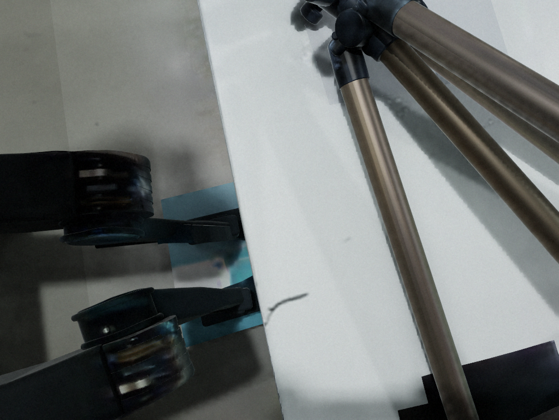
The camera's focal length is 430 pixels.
more remote of pixel 517,270 and the tripod located at 372,30 - pixel 517,270
more remote of pixel 143,181 and pixel 372,208 - pixel 143,181
more remote of pixel 274,405 and pixel 311,251 - pixel 274,405
more remote of pixel 94,239 and pixel 165,245 - pixel 165,245
the tripod located at 372,30 to pixel 311,251 straight line - 15.1 cm
Euclidean pixel 165,245–pixel 372,208 - 79.2 cm
Euclidean pixel 94,239–pixel 517,270 - 44.0 cm
